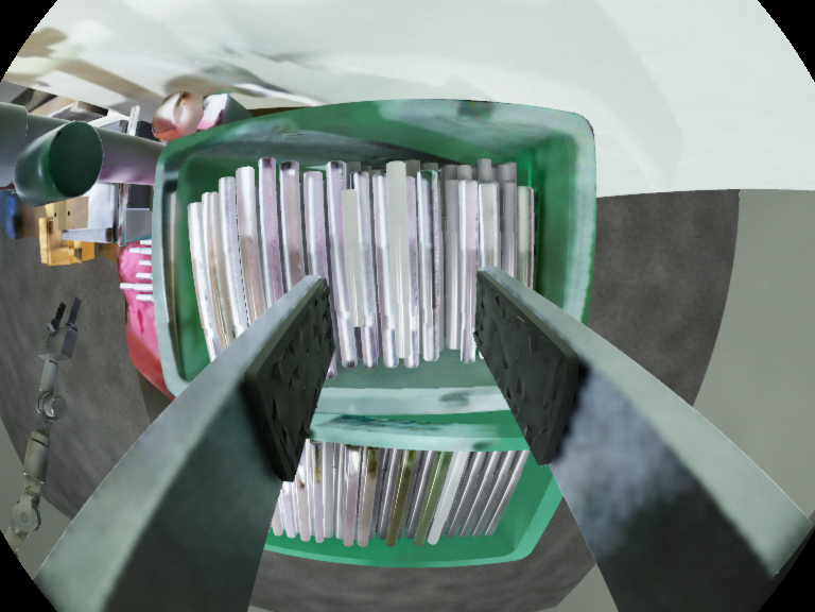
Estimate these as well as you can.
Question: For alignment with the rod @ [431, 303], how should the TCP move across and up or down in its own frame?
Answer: 22 mm right, then 36 mm down.

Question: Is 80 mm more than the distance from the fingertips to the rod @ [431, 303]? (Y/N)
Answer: N.

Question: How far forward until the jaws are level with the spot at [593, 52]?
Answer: 73 mm.

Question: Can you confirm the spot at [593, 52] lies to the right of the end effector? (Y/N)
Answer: Y.

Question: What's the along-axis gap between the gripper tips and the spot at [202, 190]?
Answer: 129 mm.

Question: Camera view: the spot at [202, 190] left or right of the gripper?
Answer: Left.

